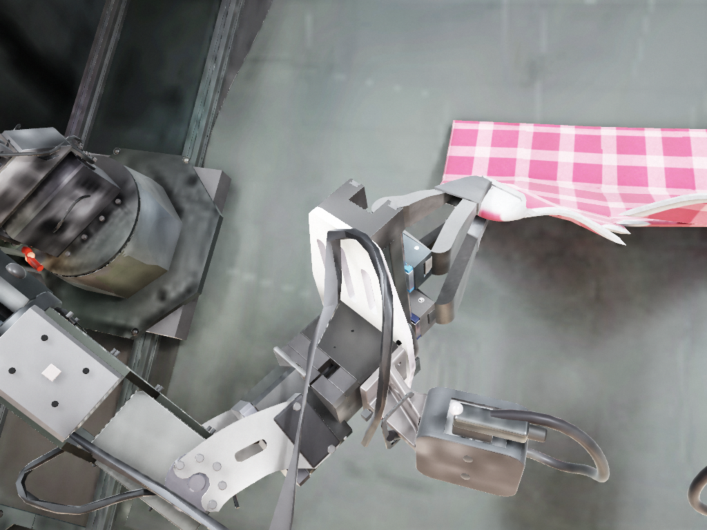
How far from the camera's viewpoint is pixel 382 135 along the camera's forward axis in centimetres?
66.8

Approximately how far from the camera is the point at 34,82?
715 mm

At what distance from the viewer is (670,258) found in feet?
1.865

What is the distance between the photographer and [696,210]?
386 mm

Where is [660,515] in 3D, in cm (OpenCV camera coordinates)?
(26.0, 21.2, 51.8)

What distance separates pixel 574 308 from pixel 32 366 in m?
0.476

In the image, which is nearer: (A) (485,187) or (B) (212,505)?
(B) (212,505)

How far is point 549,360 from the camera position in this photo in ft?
1.869

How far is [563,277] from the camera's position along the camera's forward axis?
586 millimetres

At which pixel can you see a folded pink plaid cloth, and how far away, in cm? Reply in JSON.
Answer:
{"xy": [545, 163], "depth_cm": 58.7}

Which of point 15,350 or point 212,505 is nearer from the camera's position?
point 15,350

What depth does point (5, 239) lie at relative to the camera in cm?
52.6

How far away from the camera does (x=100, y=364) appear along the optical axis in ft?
0.795

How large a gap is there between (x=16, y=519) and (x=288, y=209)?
43.8cm

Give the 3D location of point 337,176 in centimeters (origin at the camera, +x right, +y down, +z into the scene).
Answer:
(-1.7, -9.7, 66.8)

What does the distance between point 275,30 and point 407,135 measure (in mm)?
220

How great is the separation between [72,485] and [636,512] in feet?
1.817

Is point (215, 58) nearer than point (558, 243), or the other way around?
point (558, 243)
